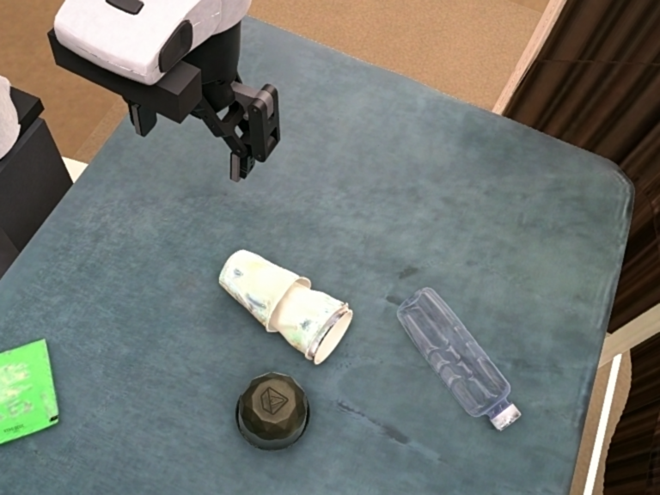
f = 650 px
> Tell me if the clear plastic water bottle at (x=431, y=331) is wider than 5.5 inches.
No.
> real length of the clear plastic water bottle at (x=431, y=331)? Tell me briefly.
About 6.4 inches.
> The clear plastic water bottle at (x=431, y=331) from the cream container at (x=332, y=339), distance? Tell me briefly.
~4.7 inches
